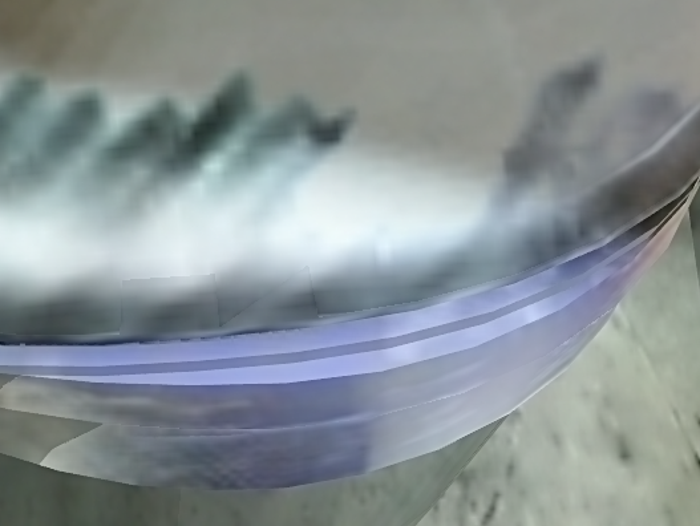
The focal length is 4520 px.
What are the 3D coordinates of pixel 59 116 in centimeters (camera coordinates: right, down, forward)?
(-4.9, -2.5, 75.8)

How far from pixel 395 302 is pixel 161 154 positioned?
4.6 cm

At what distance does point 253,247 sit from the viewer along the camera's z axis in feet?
2.48

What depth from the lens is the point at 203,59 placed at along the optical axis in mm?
761

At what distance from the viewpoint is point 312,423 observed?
31.04 inches

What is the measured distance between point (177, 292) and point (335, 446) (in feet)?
0.24

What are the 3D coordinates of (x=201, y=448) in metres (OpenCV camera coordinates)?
(-0.027, 0.033, 0.811)

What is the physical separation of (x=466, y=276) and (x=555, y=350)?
61 millimetres

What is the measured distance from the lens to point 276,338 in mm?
768

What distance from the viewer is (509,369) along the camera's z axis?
79.2cm

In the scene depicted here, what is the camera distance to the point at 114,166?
0.76m

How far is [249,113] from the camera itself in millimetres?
759

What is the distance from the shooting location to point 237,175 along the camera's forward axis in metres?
0.76

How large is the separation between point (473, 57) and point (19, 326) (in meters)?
0.09

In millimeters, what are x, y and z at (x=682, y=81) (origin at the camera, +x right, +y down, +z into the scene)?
(56, -31, 767)

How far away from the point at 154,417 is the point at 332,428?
1.49 inches

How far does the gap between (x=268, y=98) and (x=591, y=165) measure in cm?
5.5

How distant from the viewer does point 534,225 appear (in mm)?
760
